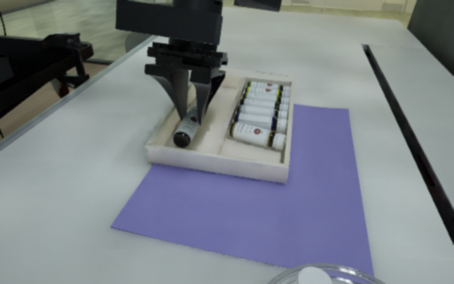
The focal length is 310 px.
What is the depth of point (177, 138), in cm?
39.1
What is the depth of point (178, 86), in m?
0.385
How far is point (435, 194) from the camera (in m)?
0.528
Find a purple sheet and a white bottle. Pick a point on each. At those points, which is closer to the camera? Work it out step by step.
Purple sheet: pixel (301, 214), depth: about 33.8 cm
White bottle: pixel (181, 135), depth: about 38.6 cm
Depths: 33.8 < 38.6
Closer to the camera: purple sheet
